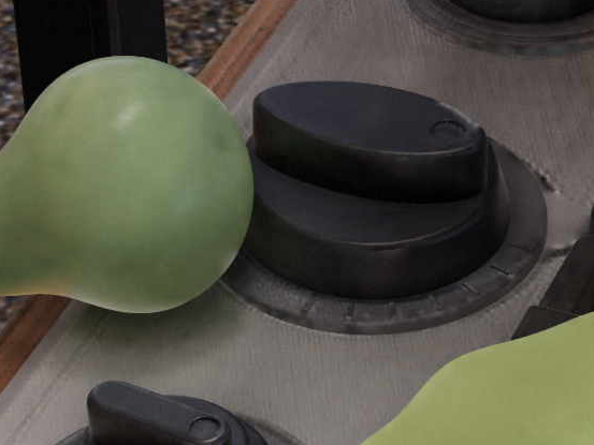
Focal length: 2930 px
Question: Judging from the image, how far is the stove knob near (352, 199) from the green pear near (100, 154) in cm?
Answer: 5.0 centimeters

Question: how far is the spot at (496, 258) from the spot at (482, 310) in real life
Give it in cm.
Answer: 1.1 centimeters

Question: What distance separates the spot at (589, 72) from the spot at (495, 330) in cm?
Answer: 7.5 centimeters

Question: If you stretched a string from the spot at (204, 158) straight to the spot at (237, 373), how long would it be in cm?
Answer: 3.6 centimeters

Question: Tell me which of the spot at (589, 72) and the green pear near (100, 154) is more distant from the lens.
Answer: the spot at (589, 72)

